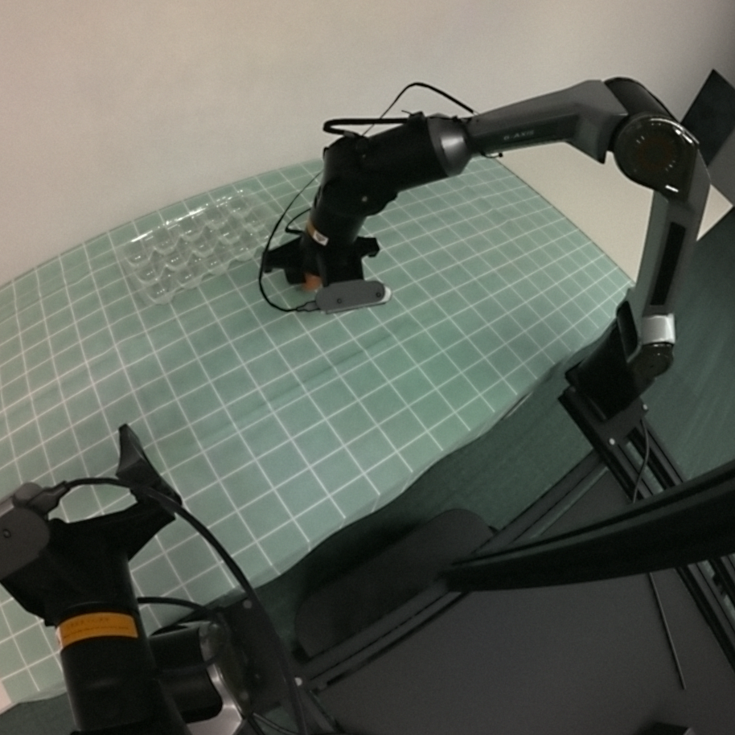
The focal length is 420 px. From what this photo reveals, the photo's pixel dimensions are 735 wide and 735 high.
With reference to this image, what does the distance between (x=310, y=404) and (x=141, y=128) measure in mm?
485

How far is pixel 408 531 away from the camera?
115.8 cm

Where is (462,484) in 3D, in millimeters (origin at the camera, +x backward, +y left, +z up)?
(-1256, -293, -362)

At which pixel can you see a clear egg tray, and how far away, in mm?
(147,253), 580 mm

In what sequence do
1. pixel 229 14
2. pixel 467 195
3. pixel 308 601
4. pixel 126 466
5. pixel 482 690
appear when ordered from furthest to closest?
pixel 308 601
pixel 467 195
pixel 229 14
pixel 482 690
pixel 126 466

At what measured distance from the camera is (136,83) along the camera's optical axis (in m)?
0.44

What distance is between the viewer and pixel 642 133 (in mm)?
221

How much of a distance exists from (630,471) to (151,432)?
63.0cm

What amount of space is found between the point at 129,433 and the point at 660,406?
192.9cm

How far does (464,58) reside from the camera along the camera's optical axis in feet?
2.40

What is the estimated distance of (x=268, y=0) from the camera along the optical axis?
1.457ft

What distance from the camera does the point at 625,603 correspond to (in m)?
0.44

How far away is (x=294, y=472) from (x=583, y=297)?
57.0 centimetres

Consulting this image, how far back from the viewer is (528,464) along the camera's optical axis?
1.32m

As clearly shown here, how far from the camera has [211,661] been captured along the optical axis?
0.19m

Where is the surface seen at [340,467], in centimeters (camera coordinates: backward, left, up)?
(-46.5, 3.0, -11.2)

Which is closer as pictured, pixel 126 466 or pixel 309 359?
pixel 126 466

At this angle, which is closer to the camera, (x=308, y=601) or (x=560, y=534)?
(x=560, y=534)
